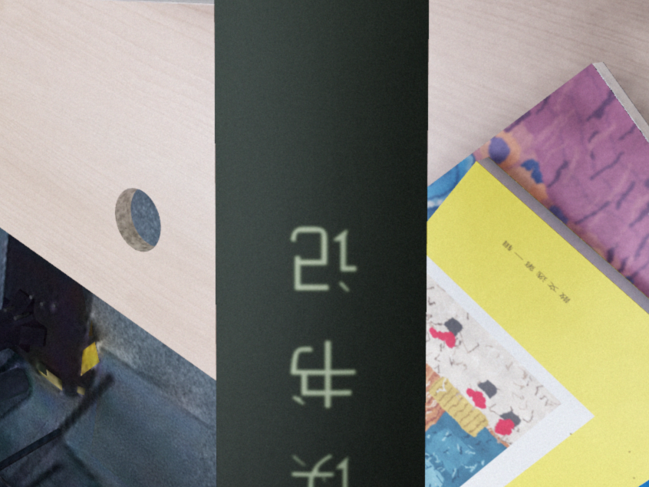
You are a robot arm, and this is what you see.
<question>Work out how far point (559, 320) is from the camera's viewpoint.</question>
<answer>about 0.309 m</answer>
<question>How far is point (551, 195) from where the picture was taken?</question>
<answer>about 0.314 m</answer>
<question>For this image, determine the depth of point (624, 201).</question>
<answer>about 0.299 m</answer>
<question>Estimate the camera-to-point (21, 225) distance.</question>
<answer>about 0.616 m</answer>
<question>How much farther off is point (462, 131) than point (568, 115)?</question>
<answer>about 0.077 m</answer>
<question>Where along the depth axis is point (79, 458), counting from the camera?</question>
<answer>about 1.876 m</answer>
